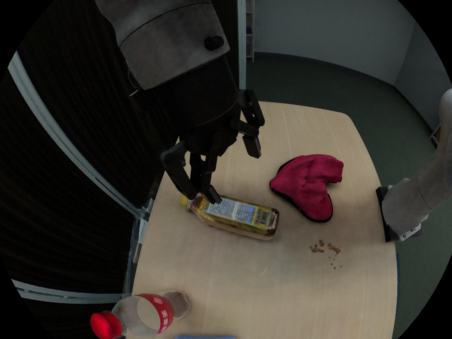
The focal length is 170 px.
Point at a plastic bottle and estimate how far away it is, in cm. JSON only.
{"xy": [248, 222], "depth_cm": 30.0}
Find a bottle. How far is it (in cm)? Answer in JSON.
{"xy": [151, 309], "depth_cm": 13.3}
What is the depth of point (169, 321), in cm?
14.9
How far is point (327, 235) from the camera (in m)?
0.322
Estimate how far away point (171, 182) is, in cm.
43.2
